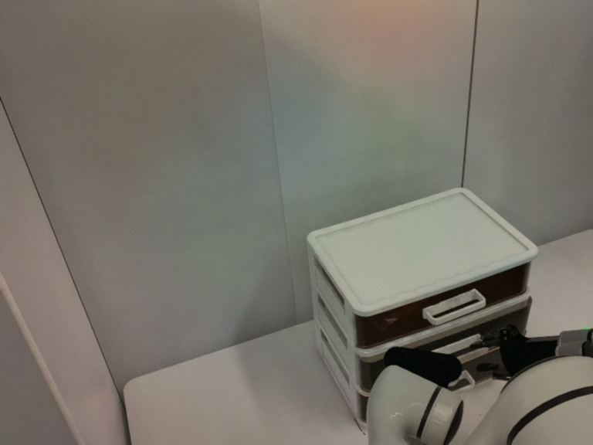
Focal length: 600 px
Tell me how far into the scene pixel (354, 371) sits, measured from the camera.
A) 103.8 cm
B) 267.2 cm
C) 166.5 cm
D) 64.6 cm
A) 103.8 cm

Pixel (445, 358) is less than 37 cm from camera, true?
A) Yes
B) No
B) No

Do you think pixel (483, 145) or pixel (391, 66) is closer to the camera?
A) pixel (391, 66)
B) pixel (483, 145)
A) pixel (391, 66)

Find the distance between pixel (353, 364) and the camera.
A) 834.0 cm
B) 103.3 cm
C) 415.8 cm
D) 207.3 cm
B) 103.3 cm

